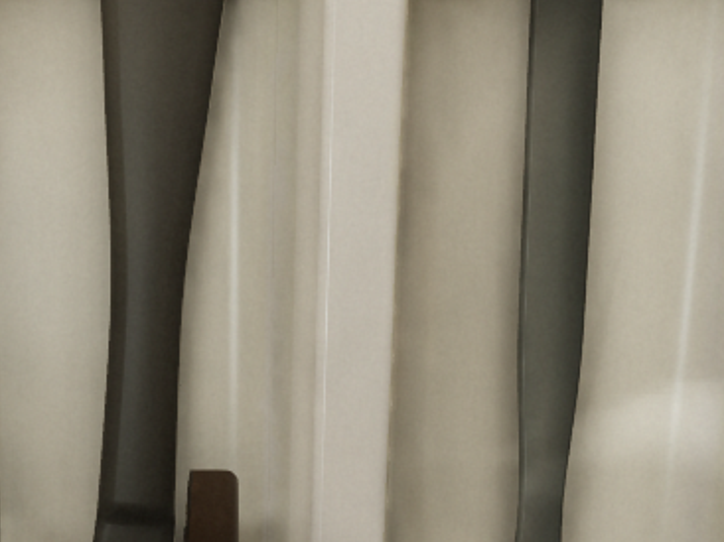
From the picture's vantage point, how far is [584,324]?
0.754ft

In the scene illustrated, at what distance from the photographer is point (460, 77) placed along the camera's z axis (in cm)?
21.6

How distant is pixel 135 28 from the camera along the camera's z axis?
20.3 cm

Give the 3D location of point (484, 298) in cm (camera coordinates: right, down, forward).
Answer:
(1.8, 0.4, 22.7)

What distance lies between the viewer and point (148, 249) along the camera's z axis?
214mm

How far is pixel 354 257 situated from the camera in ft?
0.614

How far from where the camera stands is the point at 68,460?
229 millimetres

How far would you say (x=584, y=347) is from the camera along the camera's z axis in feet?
0.758

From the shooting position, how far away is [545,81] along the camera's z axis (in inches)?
8.38

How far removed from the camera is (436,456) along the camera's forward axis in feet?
0.770
